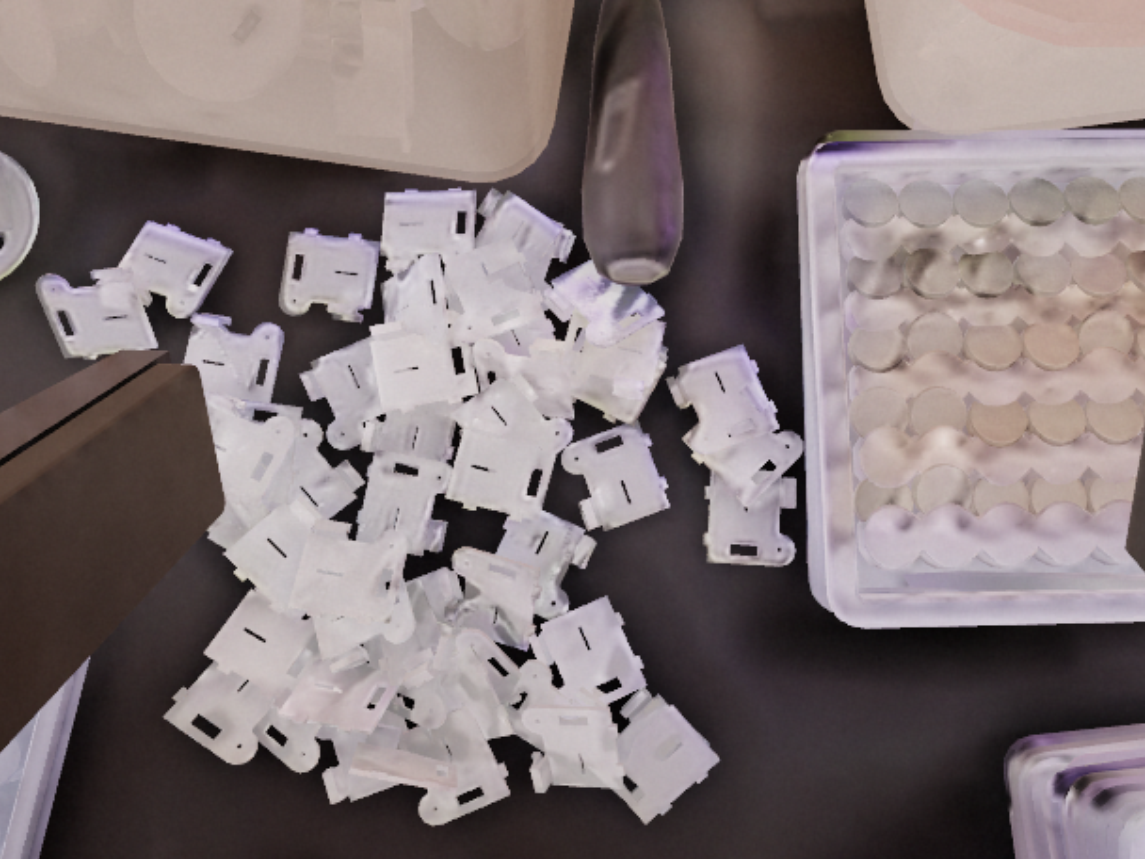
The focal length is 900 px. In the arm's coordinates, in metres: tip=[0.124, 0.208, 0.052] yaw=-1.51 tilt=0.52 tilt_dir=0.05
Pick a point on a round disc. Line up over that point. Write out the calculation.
Round disc: at (1106, 200)
Going straight down, the gripper lands at: (664, 484)
Error right in the image ≈ 0.090 m
Error up in the image ≈ 0.061 m
Image right, in the arm's axes = (cos(yaw), sin(yaw)) = (cos(-1.51), sin(-1.51)) = (0.061, -0.998)
Image up, in the arm's axes = (-sin(yaw), cos(yaw)) = (0.998, 0.061)
Move = error right × image right + error up × image up = 0.090 × (0.061, -0.998) + 0.061 × (0.998, 0.061) = (0.066, -0.086) m
Target = tip + move = (0.124, 0.208) + (0.066, -0.086) = (0.190, 0.122) m
Distance to move = √(0.066² + (-0.086)²) = 0.108 m
Already lined up (within 0.02 m)? 0.108 ≥ 0.02, so no
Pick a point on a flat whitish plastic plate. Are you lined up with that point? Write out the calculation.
Flat whitish plastic plate: at (349, 705)
Going straight down, the gripper lands at: (664, 484)
Error right in the image ≈ -0.060 m
Error up in the image ≈ -0.044 m
Image right, in the arm's axes = (cos(yaw), sin(yaw)) = (cos(-1.51), sin(-1.51)) = (0.061, -0.998)
Image up, in the arm's axes = (-sin(yaw), cos(yaw)) = (0.998, 0.061)
Move = error right × image right + error up × image up = -0.060 × (0.061, -0.998) + (-0.044) × (0.998, 0.061) = (-0.048, 0.057) m
Target = tip + move = (0.124, 0.208) + (-0.048, 0.057) = (0.076, 0.265) m
Distance to move = √((-0.048)² + 0.057²) = 0.075 m
Lined up (within 0.02 m)? 0.075 ≥ 0.02, so no
